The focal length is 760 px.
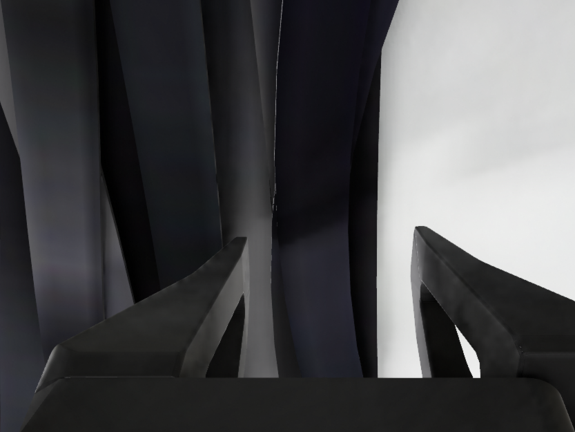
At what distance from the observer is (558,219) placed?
0.202 metres

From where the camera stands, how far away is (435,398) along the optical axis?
0.323ft

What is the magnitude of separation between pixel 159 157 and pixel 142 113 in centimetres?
1.2

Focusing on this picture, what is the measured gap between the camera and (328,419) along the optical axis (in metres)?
0.097

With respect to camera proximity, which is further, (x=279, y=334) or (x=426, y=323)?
(x=279, y=334)

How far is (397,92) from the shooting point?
0.588 feet

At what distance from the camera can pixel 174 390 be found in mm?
100

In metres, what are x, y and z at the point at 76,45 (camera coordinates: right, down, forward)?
(-0.041, -0.033, 0.149)

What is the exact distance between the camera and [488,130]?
0.185 m

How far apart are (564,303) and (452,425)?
1.30 inches

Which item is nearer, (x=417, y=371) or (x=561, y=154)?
(x=561, y=154)

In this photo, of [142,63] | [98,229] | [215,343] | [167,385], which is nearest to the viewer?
[167,385]

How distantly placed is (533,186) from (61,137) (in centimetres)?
11.6

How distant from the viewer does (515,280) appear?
0.129 metres

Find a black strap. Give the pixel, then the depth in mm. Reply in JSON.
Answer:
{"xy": [65, 135], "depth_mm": 164}

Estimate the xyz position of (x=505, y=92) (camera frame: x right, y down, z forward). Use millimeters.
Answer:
(51, -29, 178)

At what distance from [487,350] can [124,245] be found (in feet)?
0.354

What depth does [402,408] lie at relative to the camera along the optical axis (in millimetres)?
98
